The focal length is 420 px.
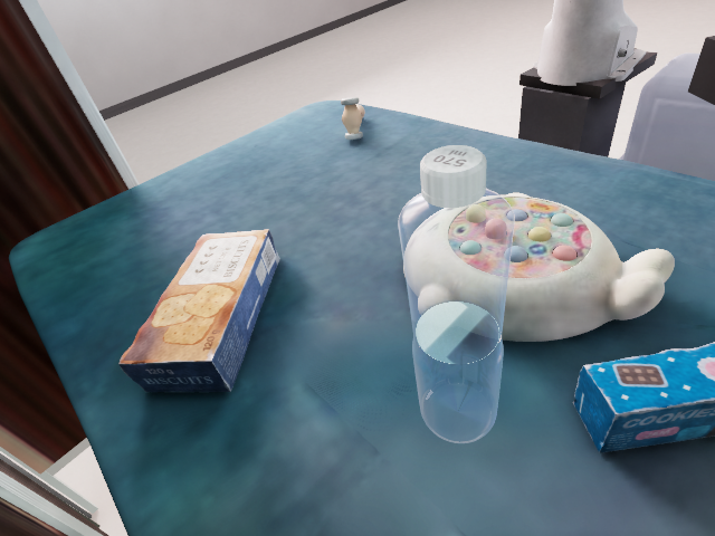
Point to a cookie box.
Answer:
(682, 394)

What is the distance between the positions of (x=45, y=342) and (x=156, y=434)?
0.238m

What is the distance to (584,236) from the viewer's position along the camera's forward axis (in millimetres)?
426

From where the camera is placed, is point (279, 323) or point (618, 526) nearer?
point (618, 526)

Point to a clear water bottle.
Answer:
[450, 281]

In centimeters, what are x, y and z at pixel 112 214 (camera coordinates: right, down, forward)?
(-42.9, -9.3, 74.0)

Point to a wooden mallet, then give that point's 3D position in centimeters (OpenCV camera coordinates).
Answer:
(355, 113), at (-0.3, -28.4, 77.5)

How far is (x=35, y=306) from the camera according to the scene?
571mm

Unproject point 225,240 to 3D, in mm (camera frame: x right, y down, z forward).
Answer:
(-165, -34, 526)

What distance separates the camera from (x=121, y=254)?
25.09 inches

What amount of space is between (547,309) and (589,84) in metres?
0.604

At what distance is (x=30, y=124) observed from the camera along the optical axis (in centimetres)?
70.4

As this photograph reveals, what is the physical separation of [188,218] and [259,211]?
12.3 cm

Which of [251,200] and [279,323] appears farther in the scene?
[251,200]

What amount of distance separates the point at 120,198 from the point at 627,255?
2.670ft

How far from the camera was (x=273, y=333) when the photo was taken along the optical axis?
464 mm

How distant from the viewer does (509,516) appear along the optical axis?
11.62 inches

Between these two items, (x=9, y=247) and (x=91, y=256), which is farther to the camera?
(x=9, y=247)

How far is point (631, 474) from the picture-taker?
0.303 m

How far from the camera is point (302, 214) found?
2.093 ft
